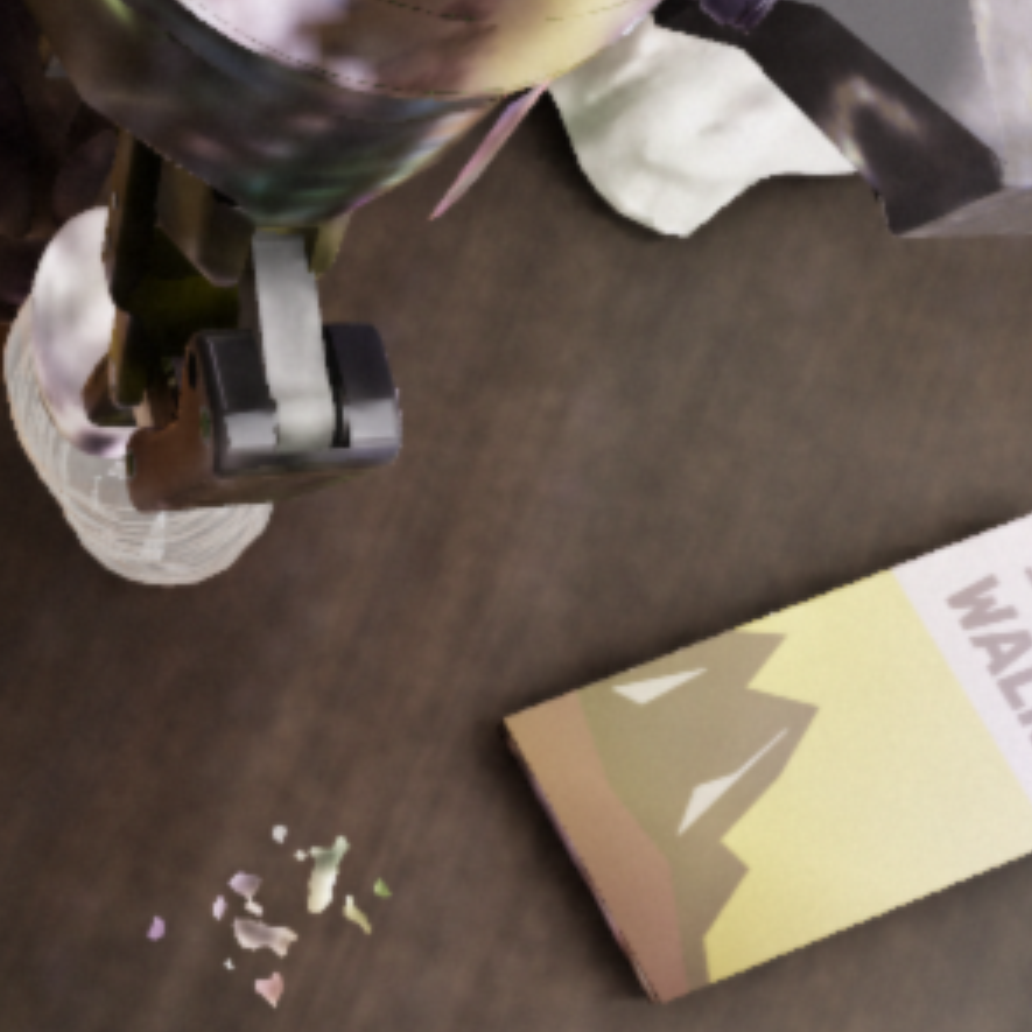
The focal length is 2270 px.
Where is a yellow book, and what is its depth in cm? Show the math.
Pixel: (771, 764)
Edge pixels: (799, 605), (919, 896)
Apparent size = sqrt((919 - 799)**2 + (896 - 605)**2) = 315 px
Physical size ~ 8.7 cm
Depth = focal length * physical size / apparent size = 2270 * 8.7 / 315 = 62.7 cm
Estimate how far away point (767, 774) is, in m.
0.635
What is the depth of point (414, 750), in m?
0.650
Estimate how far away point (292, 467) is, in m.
0.327
